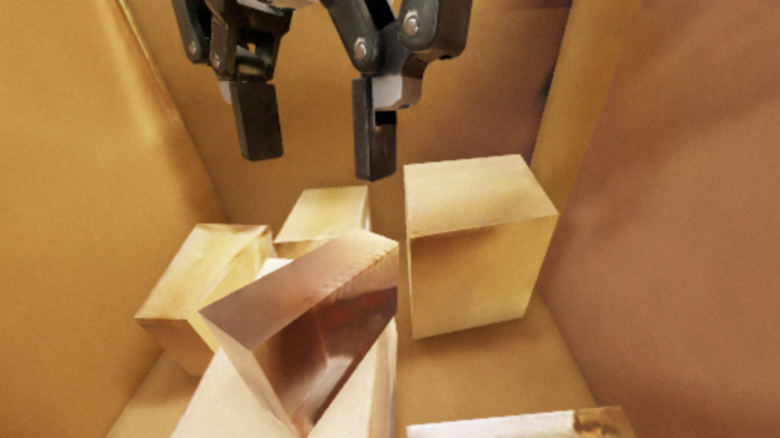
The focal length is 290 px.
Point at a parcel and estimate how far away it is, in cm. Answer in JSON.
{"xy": [285, 314], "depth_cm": 15.1}
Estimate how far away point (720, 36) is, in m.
0.192
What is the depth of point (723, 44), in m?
0.191
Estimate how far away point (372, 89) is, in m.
0.102
